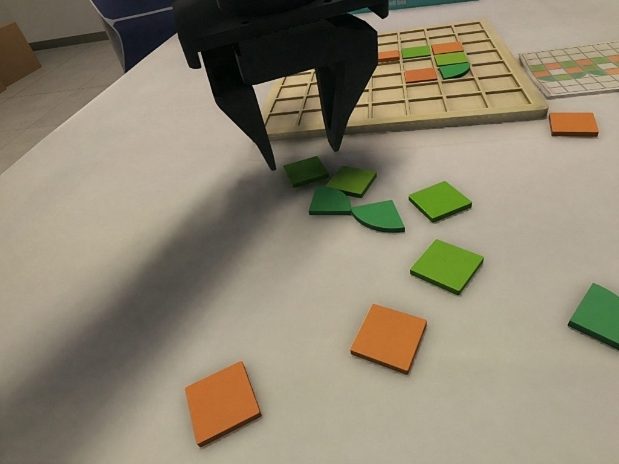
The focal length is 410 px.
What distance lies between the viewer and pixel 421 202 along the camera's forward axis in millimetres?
236

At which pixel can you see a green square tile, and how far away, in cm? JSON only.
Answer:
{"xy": [458, 270], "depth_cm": 19.4}

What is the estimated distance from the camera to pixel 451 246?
0.677 feet

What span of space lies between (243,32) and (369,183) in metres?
0.118

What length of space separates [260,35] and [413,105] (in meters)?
0.174

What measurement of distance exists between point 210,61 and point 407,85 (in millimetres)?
196

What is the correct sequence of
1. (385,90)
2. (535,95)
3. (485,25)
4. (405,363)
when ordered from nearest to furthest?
(405,363), (535,95), (385,90), (485,25)

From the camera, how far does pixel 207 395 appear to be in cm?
16.7

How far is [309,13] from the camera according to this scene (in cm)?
18.7

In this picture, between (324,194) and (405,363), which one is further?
(324,194)

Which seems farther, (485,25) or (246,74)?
(485,25)

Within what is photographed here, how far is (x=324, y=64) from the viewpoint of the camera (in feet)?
0.672

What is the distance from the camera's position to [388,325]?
178 mm

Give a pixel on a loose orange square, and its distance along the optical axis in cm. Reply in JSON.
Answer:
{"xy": [216, 412], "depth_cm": 16.1}

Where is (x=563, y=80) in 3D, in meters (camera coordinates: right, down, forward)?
(0.202, -0.121, 0.324)

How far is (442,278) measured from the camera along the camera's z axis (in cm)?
19.2

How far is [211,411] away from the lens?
162mm

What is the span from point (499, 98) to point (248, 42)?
0.699 feet

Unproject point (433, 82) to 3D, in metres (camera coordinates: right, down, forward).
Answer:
(0.106, -0.128, 0.347)
